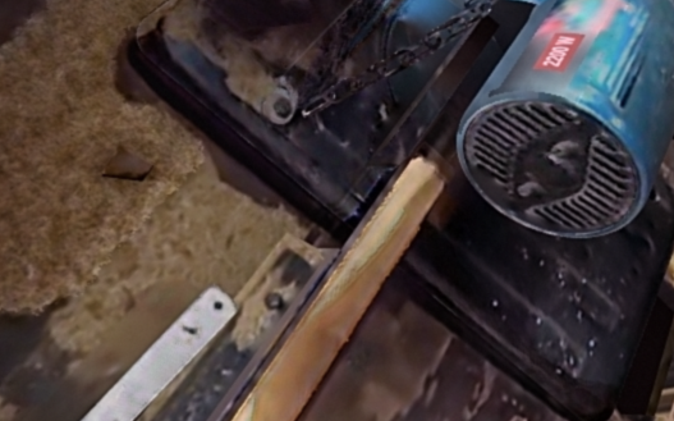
<question>How much is the distance from the long metal rail near x=191, y=403 to the spot at pixel x=1, y=228? Measure in cm. Answer in JSON.</question>
<answer>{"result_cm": 14.6}</answer>
<question>I want to know how far the spot at pixel x=271, y=270 is from the camera. Measure in cm. Answer in JSON.</question>
<answer>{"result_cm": 45.9}</answer>
<question>Is the spot at pixel x=420, y=32 less than 90 centimetres from the camera? Answer in JSON.</question>
<answer>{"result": true}</answer>
<question>In terms of depth, which comes first from the camera: the spot at pixel x=1, y=228 or the spot at pixel x=462, y=108? Answer in JSON.</question>
<answer>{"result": "spot at pixel x=1, y=228"}</answer>
<question>How far are the spot at pixel x=51, y=22 and the spot at pixel x=420, y=32 from each other? Measure in cm. Answer in JSON.</question>
<answer>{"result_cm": 28.2}</answer>
<question>Relative to the camera, is the spot at pixel x=564, y=241 farther off than the long metal rail near x=191, y=403? Answer in JSON.</question>
<answer>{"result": true}</answer>
